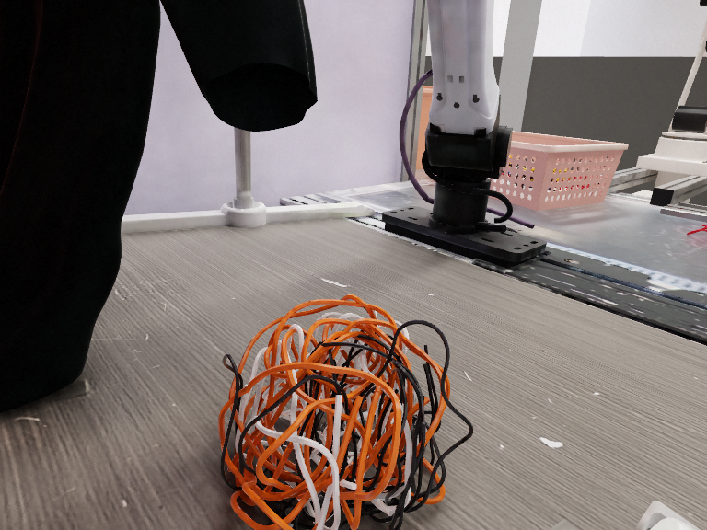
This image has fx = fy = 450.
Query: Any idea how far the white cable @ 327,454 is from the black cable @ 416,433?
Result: 34 millimetres
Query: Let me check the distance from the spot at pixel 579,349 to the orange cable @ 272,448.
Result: 255 millimetres
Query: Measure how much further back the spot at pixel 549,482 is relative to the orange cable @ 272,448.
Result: 56 millimetres
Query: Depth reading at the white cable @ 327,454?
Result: 162 millimetres
